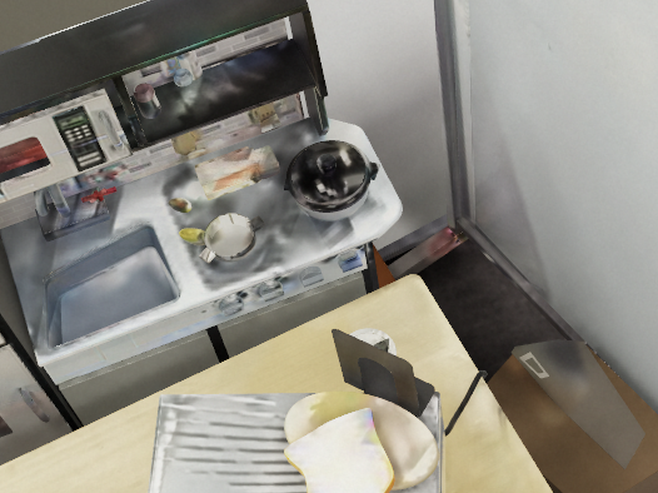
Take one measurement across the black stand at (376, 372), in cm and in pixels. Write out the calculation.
Actual span ≈ 14.4 cm
Edges: (337, 355), (431, 397)
Span in the image = √((431 - 337)² + (397 - 355)²) = 103 px
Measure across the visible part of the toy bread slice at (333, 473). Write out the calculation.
Actual span ≈ 11.1 cm
Edges: (306, 488), (383, 449)
Span in the image = √((383 - 306)² + (488 - 449)²) = 86 px
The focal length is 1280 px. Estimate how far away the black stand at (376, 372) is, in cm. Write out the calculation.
Depth = focal length × actual span / span in the image = 1280 × 14.4 / 103 = 179.0 cm
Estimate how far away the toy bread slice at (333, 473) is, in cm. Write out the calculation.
Depth = focal length × actual span / span in the image = 1280 × 11.1 / 86 = 165.2 cm
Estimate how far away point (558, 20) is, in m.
2.07
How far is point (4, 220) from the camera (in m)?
2.20
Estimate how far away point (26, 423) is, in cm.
221.1
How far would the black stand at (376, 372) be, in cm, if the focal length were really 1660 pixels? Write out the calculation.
Depth = focal length × actual span / span in the image = 1660 × 14.4 / 103 = 232.1 cm
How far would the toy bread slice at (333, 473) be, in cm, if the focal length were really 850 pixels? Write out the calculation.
Depth = focal length × actual span / span in the image = 850 × 11.1 / 86 = 109.7 cm
